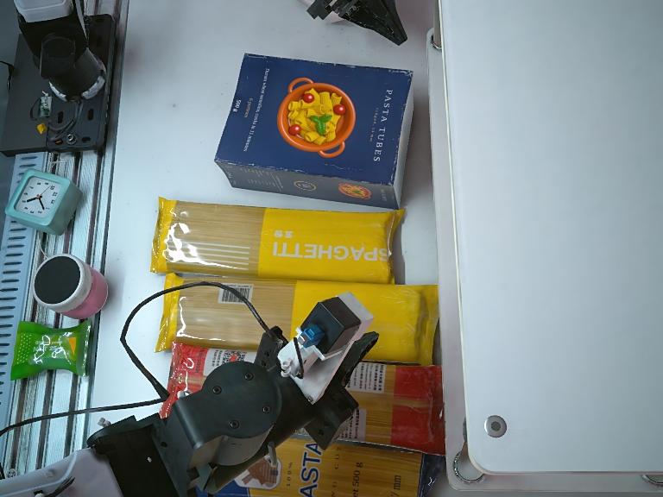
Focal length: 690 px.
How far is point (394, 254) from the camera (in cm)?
76.0
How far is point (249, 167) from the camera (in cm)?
74.3
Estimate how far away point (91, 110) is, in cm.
86.2
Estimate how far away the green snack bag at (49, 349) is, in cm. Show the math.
Physical size: about 8.5 cm
Edges: (13, 350), (87, 349)
Size in pixels = sqrt((87 - 13)^2 + (350 - 349)^2) = 74 px
Distance from the camera = focal length * physical size / size in pixels = 690 * 8.5 / 74 = 79.3 cm
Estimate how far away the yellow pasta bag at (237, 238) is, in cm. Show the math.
Physical size: about 26.7 cm
Edges: (154, 235), (391, 246)
Size in pixels = sqrt((391 - 154)^2 + (246 - 235)^2) = 237 px
Distance from the camera = focal length * physical size / size in pixels = 690 * 26.7 / 237 = 77.7 cm
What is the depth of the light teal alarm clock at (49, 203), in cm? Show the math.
Physical size: about 7.1 cm
Edges: (16, 187), (72, 215)
Size in pixels = sqrt((72 - 16)^2 + (215 - 187)^2) = 63 px
Distance from the camera = focal length * physical size / size in pixels = 690 * 7.1 / 63 = 77.8 cm
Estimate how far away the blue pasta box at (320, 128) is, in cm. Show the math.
Physical size: about 20.4 cm
Edges: (228, 116), (408, 140)
Size in pixels = sqrt((408 - 228)^2 + (140 - 116)^2) = 182 px
Distance from the camera = focal length * physical size / size in pixels = 690 * 20.4 / 182 = 77.3 cm
